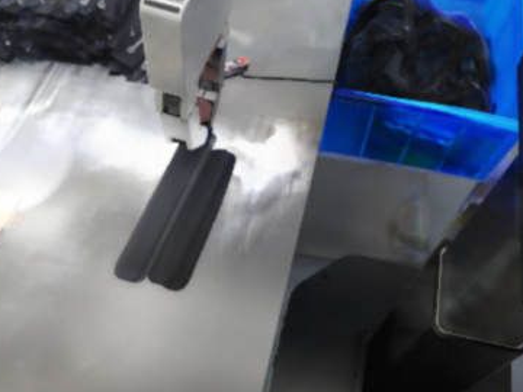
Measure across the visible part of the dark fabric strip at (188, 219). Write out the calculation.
Physical size: about 19.1 cm
Opposite edges: (157, 284), (224, 149)
Size in the image = sqrt((224 - 157)^2 + (284 - 149)^2) = 151 px
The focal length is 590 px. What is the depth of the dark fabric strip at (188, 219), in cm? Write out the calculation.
Depth = focal length * physical size / size in the image = 590 * 19.1 / 151 = 74.6 cm
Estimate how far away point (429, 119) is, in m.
1.01
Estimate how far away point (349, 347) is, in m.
1.28
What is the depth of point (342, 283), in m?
1.36
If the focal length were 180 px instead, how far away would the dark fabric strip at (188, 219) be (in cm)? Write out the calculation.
Depth = focal length * physical size / size in the image = 180 * 19.1 / 151 = 22.8 cm
